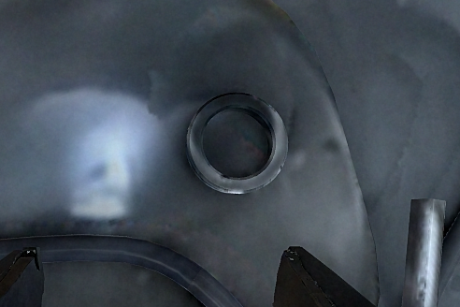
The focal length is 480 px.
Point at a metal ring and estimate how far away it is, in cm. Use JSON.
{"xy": [220, 105], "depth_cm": 14.9}
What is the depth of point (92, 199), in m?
0.151
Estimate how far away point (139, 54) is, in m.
0.157
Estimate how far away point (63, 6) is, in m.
0.157
